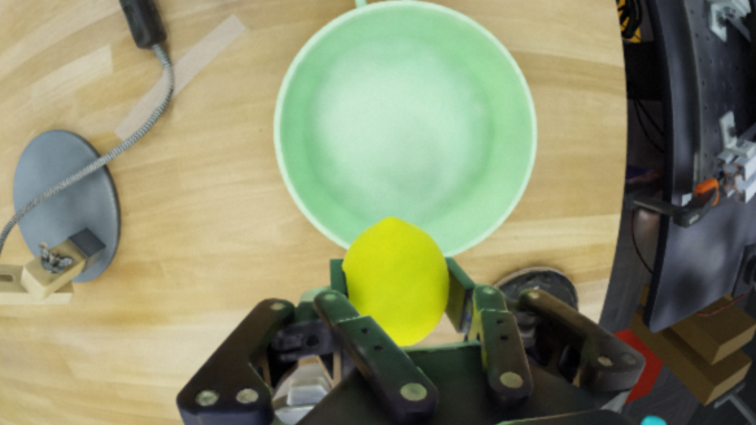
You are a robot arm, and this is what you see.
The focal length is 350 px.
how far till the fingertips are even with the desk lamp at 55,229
approx. 0.093 metres
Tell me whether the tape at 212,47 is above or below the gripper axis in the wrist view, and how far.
0.135 metres up
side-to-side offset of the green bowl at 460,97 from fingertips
0.062 metres to the right
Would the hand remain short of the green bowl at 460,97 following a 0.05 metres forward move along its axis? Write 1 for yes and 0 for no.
1
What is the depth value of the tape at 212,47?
approx. 0.209 metres
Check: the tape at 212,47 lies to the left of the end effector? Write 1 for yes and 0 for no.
1
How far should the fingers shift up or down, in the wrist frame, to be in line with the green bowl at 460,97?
0.097 metres up
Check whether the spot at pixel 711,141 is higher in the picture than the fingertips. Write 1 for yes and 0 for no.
1
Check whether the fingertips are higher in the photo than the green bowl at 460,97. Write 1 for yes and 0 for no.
0
